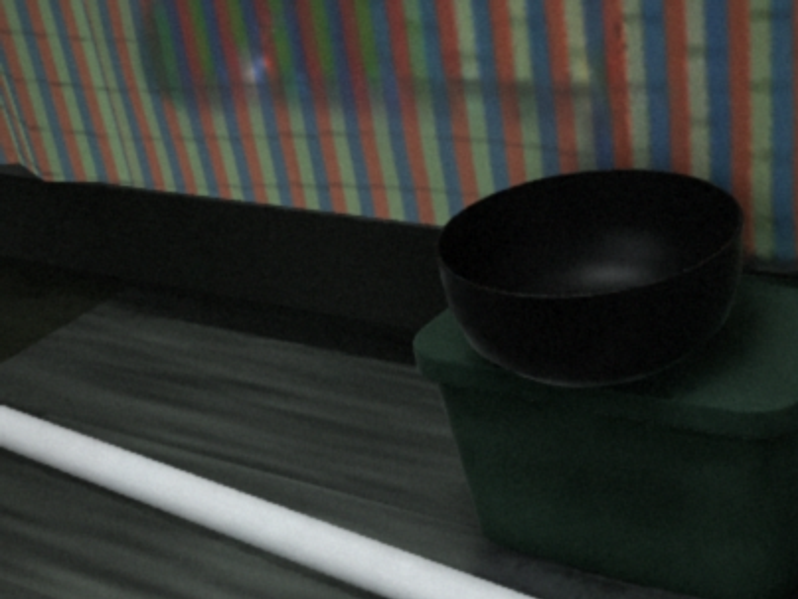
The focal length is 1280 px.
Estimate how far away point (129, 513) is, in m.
0.980
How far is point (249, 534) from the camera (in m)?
0.894
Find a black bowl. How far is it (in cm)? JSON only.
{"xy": [652, 289], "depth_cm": 68.0}
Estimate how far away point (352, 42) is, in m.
0.921
